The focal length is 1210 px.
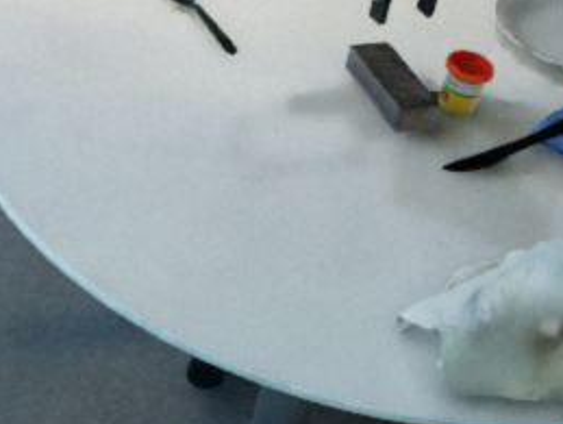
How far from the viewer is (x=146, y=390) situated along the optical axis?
2385 millimetres

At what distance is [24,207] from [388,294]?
332 mm

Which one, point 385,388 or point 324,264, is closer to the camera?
point 385,388

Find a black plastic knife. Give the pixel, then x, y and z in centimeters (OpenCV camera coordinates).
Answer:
[483,157], at (20.5, -5.7, 125.8)

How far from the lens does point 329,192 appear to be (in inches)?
46.42

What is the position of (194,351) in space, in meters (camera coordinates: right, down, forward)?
(-0.071, 0.112, 0.990)

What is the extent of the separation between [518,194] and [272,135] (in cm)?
25.1

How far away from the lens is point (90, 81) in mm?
1243

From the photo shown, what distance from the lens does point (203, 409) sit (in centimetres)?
237.8

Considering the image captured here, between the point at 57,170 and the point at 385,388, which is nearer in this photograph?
the point at 385,388

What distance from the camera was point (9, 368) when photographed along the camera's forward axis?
7.722ft

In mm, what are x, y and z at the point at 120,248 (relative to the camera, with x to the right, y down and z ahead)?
(-142, 33, 1059)

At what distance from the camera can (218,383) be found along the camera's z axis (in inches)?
94.75

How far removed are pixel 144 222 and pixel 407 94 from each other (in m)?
0.348

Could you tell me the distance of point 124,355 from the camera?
244.2cm

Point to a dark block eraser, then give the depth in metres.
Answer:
(394, 77), 1.306 metres

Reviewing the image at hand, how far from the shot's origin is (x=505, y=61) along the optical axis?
4.702 feet

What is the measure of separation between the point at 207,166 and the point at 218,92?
12.9 centimetres

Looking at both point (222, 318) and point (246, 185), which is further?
point (246, 185)
